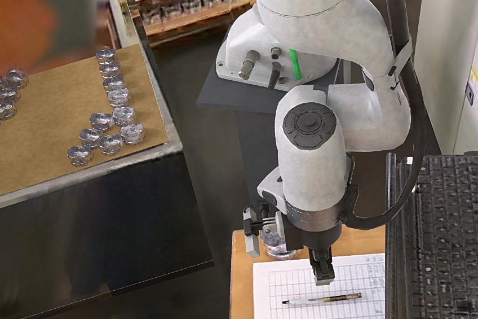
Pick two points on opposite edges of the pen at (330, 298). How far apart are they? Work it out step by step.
Real span ~ 13.6 cm
Opposite edges: (282, 303), (361, 295)
Span in the image = sqrt((361 - 282)**2 + (303 - 295)**2) = 79 px
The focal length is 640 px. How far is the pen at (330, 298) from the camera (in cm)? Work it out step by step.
Distance = focal length * real span / span in the image = 640 * 13.6 / 79 = 110.2 cm
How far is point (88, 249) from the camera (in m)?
1.61
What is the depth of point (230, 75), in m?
1.19
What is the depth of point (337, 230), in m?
0.95
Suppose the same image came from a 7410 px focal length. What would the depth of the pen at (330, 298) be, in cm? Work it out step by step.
Distance = focal length * real span / span in the image = 7410 * 13.6 / 79 = 1275.6 cm
